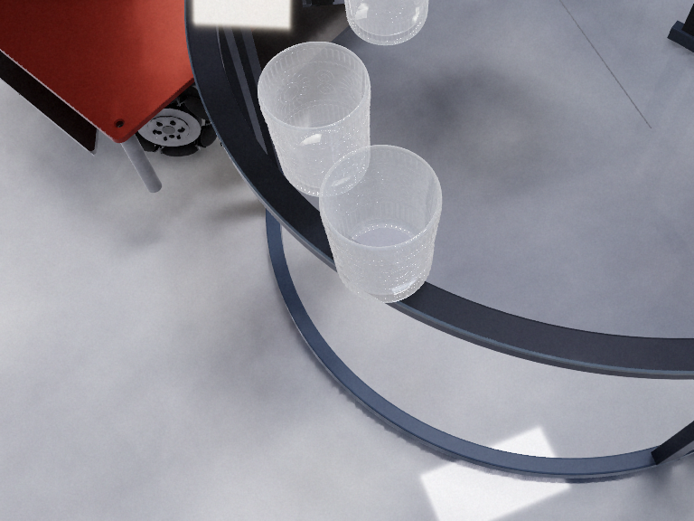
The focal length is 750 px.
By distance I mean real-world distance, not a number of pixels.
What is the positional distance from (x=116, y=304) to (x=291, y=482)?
0.35 metres

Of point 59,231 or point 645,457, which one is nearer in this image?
point 645,457

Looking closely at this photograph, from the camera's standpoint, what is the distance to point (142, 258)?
3.532ft

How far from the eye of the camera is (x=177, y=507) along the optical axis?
3.012ft

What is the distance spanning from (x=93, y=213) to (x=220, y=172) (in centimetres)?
19.8

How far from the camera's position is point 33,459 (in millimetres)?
957

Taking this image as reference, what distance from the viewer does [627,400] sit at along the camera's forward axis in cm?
93.8

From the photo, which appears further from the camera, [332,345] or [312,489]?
[332,345]

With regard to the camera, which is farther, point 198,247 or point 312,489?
point 198,247

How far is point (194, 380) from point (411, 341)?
0.956 ft

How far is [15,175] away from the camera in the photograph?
1.16m

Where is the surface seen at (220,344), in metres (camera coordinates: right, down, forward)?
(-0.170, 0.113, 1.009)

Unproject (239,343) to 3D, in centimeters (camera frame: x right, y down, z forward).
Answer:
(-14.4, 11.1, 100.8)

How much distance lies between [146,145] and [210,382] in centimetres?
36.8

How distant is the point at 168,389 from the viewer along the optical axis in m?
0.99

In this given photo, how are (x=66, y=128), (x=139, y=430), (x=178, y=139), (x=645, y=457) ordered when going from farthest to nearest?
(x=178, y=139) > (x=66, y=128) > (x=139, y=430) > (x=645, y=457)

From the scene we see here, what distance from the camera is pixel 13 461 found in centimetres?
95.8

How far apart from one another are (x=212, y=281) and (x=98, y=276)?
0.17m

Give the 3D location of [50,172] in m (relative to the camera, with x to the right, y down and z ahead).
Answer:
(-0.458, -0.136, 1.155)

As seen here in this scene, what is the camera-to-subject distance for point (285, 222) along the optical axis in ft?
1.92

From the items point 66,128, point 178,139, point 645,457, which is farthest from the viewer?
point 178,139

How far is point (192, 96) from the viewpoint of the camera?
1.04 meters

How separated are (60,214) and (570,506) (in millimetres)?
814
